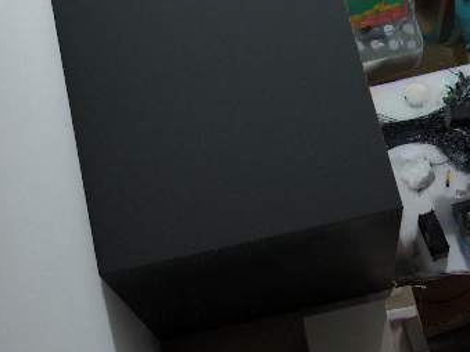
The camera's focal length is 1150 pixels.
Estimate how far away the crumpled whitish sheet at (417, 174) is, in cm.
341.6
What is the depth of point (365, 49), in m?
3.796
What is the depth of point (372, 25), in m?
3.828
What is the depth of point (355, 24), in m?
3.787
